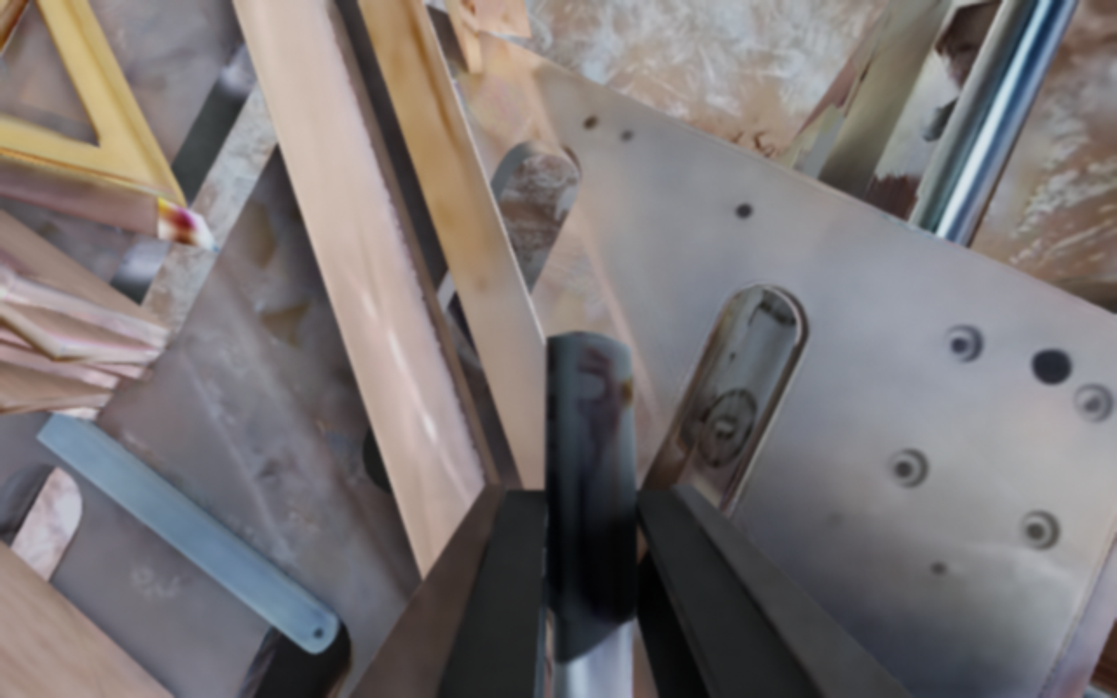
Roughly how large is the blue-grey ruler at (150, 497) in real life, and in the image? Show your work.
True span ≈ 17.3 cm
Edge pixels: (48, 417), (332, 640)
Span in pixels = √((332 - 48)² + (640 - 417)²) = 361 px
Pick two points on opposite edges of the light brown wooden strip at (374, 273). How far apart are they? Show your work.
True span ≈ 4.2 cm
Edge pixels: (326, 290), (423, 257)
Span in pixels = √((423 - 326)² + (290 - 257)²) = 102 px
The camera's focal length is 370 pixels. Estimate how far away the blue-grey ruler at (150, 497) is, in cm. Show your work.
Distance = focal length × true span / span in pixels = 370 × 17.3 / 361 = 17.7 cm
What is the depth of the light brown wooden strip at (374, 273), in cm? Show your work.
Distance = focal length × true span / span in pixels = 370 × 4.2 / 102 = 15.2 cm
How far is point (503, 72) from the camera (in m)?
0.186
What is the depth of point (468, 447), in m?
0.149
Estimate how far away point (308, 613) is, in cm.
17.4
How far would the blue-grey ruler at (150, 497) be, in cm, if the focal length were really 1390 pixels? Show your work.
Distance = focal length × true span / span in pixels = 1390 × 17.3 / 361 = 66.6 cm
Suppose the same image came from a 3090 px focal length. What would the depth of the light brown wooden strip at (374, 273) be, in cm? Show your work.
Distance = focal length × true span / span in pixels = 3090 × 4.2 / 102 = 127.2 cm
